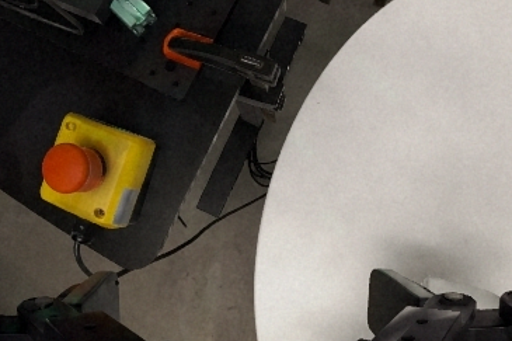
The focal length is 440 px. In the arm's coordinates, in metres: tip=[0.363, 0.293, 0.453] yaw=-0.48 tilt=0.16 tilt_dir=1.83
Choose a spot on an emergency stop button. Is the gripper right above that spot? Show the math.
Emergency stop button: pixel (63, 163)
Spot straight below the gripper: (265, 234)
Error right in the image: about -0.134 m
Error up in the image: about 0.061 m
Image right, in the arm's axes = (cos(yaw), sin(yaw)) = (cos(-0.48), sin(-0.48)) = (0.887, -0.462)
Image up, in the arm's axes = (-sin(yaw), cos(yaw)) = (0.462, 0.887)
Move = error right * image right + error up * image up = -0.134 * (0.887, -0.462) + 0.061 * (0.462, 0.887) = (-0.091, 0.116) m
Target = tip + move = (0.363, 0.293) + (-0.091, 0.116) = (0.272, 0.409) m
Distance to move = sqrt((-0.091)^2 + 0.116^2) = 0.147 m
Lined up (within 0.02 m)? 0.147 >= 0.02, so no
